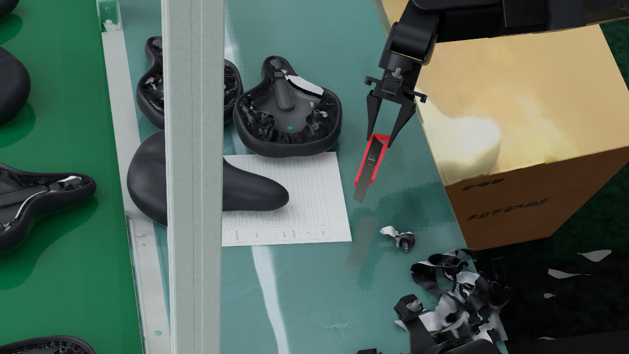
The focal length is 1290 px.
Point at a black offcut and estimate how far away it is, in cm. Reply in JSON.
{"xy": [486, 294], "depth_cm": 203.7}
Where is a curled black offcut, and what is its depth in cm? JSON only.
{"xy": [446, 261], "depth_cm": 207.6}
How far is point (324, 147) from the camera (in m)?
2.228
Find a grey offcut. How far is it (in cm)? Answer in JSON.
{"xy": [487, 329], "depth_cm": 198.8}
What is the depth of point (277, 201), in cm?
212.0
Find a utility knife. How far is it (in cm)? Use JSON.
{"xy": [368, 169], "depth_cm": 209.1}
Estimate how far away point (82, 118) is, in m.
2.310
